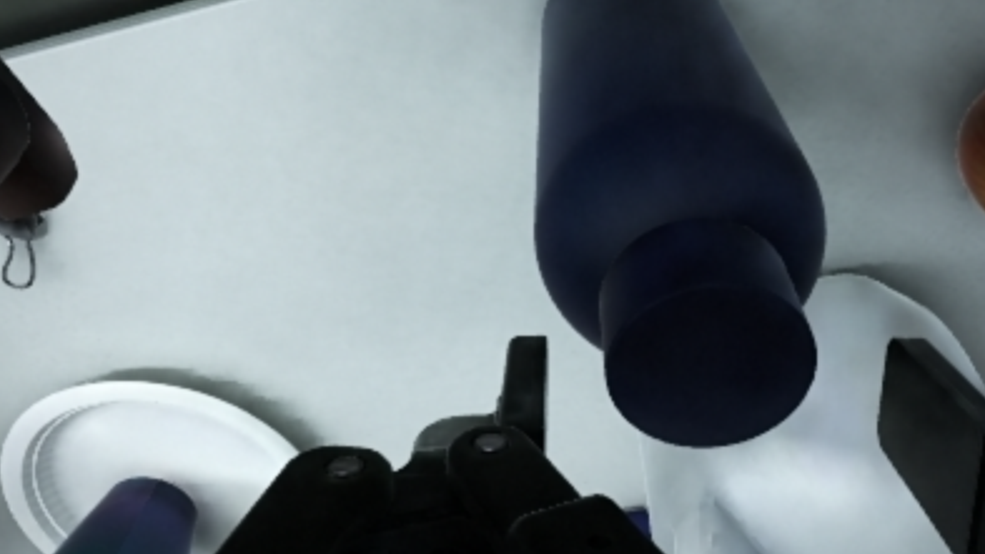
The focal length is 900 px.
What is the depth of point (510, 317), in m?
0.445
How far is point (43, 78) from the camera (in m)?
0.385
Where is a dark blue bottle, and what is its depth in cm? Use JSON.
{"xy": [610, 43], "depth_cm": 25.5}
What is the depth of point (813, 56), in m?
0.376
